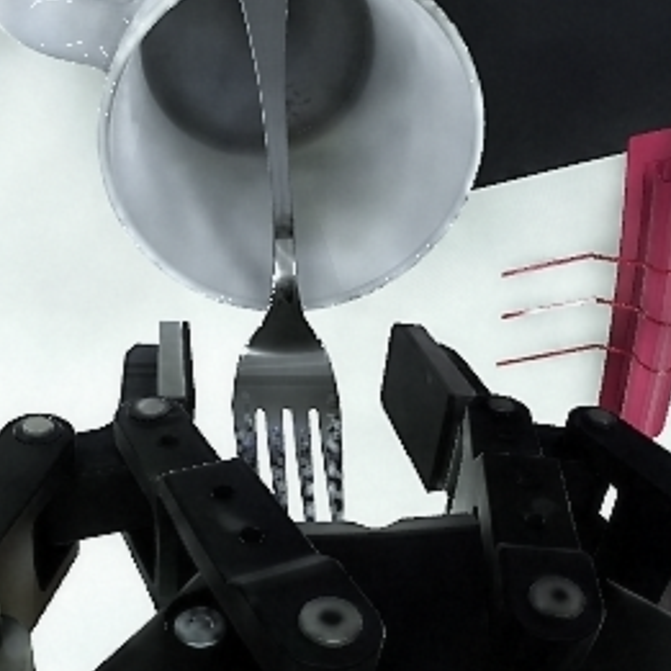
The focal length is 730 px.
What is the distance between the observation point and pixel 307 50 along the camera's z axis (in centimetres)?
23.2

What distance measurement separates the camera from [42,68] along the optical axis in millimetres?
225

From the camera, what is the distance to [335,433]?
17.1 cm

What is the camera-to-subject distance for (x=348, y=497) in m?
0.40

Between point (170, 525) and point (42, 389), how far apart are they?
0.24 m

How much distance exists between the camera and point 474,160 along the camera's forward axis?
6.48 inches

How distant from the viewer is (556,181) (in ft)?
0.98

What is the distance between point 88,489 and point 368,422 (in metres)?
0.26

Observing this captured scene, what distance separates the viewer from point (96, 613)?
43.1 cm

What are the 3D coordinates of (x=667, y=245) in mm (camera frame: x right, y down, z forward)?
(149, -36, 301)

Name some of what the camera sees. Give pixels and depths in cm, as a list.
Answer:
- silver fork [263, 368]: 17.4 cm
- dark pink roll [656, 168]: 29.4 cm

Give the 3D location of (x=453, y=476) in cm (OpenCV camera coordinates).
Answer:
(2.2, 2.6, 13.3)

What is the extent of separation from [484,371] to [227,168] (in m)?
0.18

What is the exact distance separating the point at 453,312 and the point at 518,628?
10.37 inches

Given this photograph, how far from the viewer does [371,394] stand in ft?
1.15
